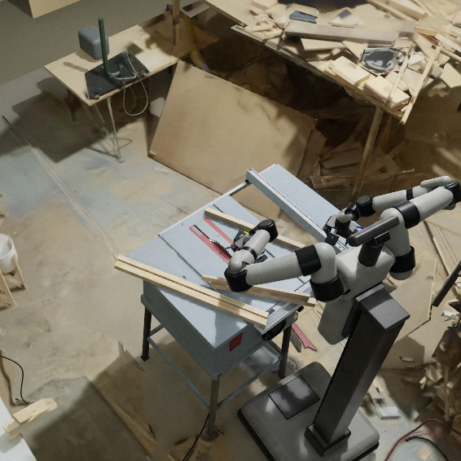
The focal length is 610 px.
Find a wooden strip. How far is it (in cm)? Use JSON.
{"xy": [261, 312], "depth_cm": 231.8}
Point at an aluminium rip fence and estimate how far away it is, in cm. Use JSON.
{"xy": [279, 199], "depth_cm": 265.2}
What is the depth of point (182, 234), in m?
2.59
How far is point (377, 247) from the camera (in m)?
1.84
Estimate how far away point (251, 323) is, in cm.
233.4
